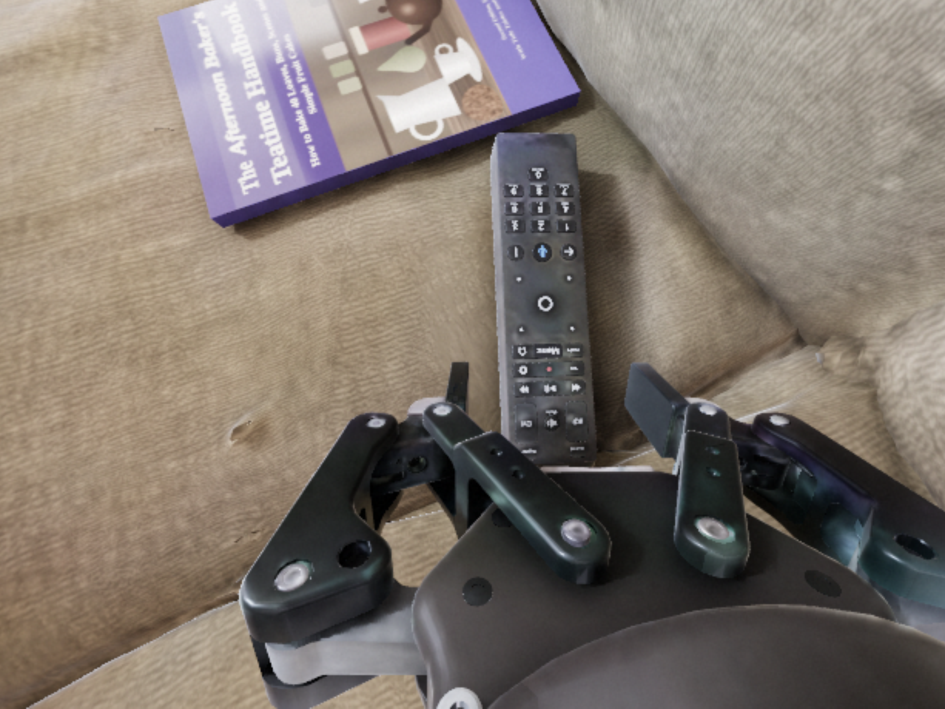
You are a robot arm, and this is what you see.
<question>Would the hand remain short of point column 318, row 398 following a 0.85 inches forward move along its axis?</question>
<answer>Yep.</answer>
<question>Please report the up or down distance, in the wrist camera image, between the gripper's pointing line and the black remote @ column 538, row 392.</question>
<answer>Down by 0.6 inches.</answer>
<question>Please tell me the depth of the black remote @ column 538, row 392 as seen from the camera.</question>
<answer>About 7.3 inches.</answer>
<question>how far is point column 247, row 190 in front of gripper along the direction its pointing</question>
<answer>About 3.3 inches.</answer>
<question>lateral/vertical alignment correction for point column 318, row 398</question>
<answer>Left by 4.6 inches, down by 1.1 inches.</answer>
<question>To get my fingers lined up with point column 247, row 190, which way and how far do I move sideways?</question>
<answer>Left by 6.3 inches.</answer>
